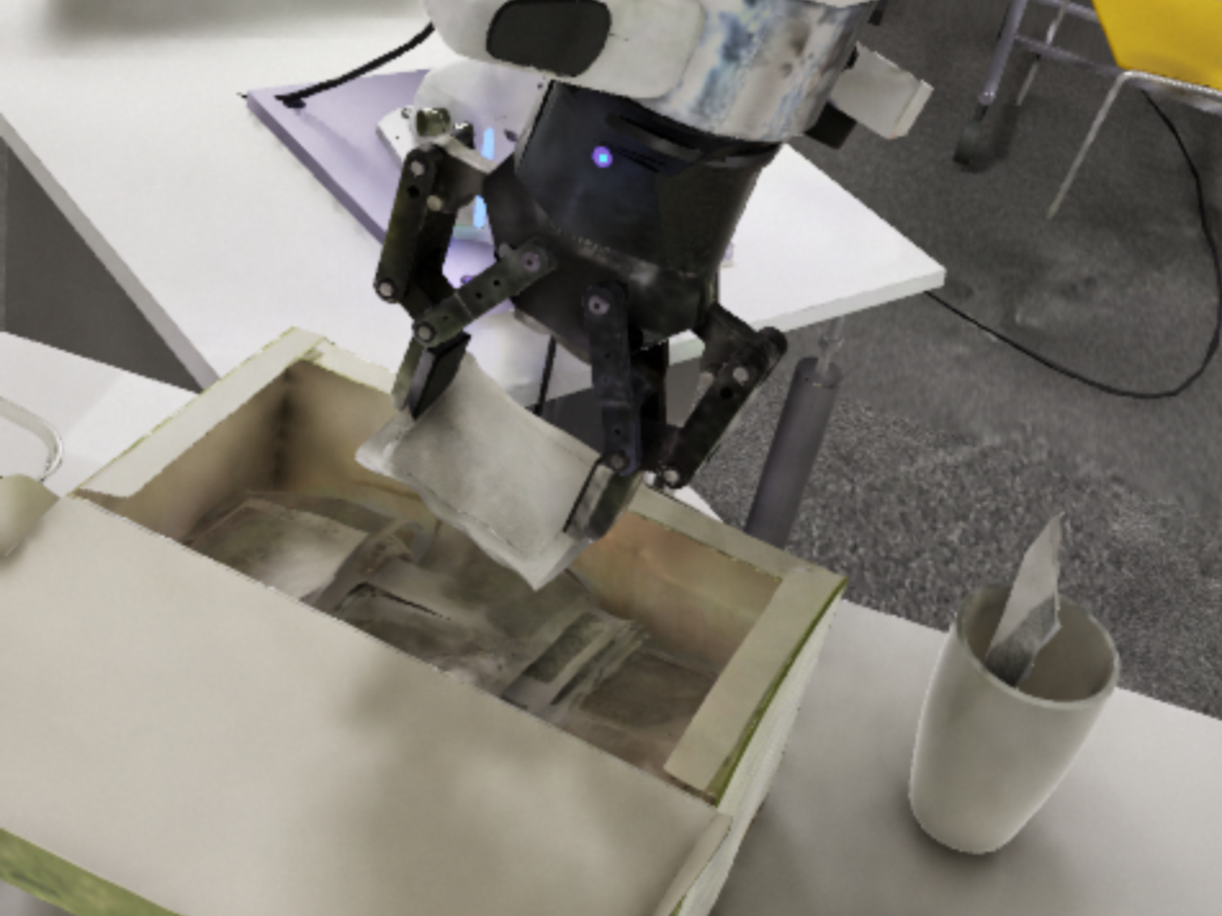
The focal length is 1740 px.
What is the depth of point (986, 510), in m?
2.434
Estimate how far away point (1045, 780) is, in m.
0.700
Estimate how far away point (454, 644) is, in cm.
66.0
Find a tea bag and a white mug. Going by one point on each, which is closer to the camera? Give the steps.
Tea bag: pixel (500, 497), depth ≈ 58.7 cm
White mug: pixel (981, 804), depth ≈ 70.6 cm
Comparison: 58.7 < 70.6
Answer: tea bag
